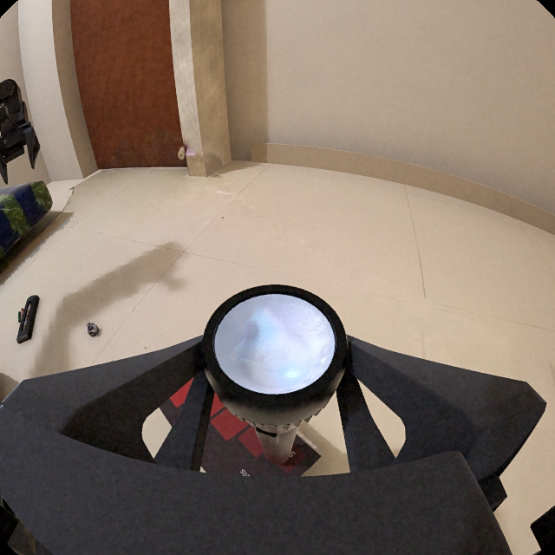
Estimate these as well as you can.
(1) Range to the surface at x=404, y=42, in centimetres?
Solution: I'd estimate 61.5 centimeters.
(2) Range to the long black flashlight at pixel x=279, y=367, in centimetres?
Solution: I'd estimate 8.8 centimeters.
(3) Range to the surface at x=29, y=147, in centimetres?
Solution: I'd estimate 30.2 centimeters.
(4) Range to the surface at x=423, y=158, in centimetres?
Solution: I'd estimate 91.0 centimeters.
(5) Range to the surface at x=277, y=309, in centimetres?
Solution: I'd estimate 9.3 centimeters.
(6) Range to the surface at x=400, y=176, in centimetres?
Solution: I'd estimate 99.7 centimeters.
